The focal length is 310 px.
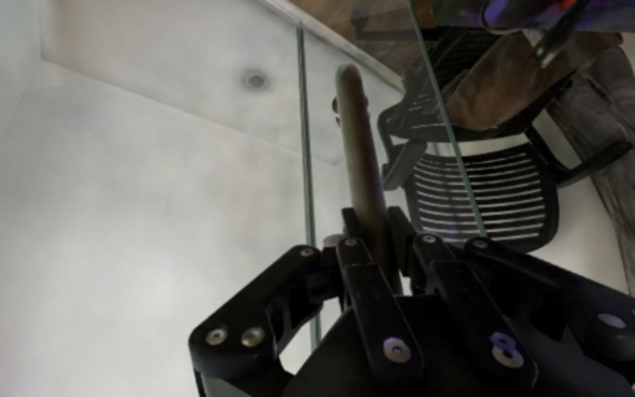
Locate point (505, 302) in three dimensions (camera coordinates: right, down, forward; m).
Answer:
(0.074, 0.041, 0.122)

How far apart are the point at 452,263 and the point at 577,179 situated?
1060mm

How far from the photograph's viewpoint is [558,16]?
41.4 cm

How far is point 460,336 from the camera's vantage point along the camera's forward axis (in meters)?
0.080

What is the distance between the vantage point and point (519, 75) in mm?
823

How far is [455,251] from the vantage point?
0.128 metres

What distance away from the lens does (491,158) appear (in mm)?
1024

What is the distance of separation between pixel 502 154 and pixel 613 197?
0.299 meters

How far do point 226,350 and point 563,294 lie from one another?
102mm

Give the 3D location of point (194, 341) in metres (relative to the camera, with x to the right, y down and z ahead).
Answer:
(-0.033, 0.038, 0.081)

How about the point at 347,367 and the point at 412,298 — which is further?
the point at 412,298

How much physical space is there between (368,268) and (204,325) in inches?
2.07

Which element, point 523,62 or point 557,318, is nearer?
point 557,318

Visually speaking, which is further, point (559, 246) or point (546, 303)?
point (559, 246)

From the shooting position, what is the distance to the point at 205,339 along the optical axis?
0.268 feet

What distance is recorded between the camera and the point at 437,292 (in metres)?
0.102

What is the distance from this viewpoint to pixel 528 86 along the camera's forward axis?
32.89 inches

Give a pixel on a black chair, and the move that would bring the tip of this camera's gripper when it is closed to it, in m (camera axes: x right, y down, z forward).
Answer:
(538, 155), offset (0.651, -0.145, 0.773)
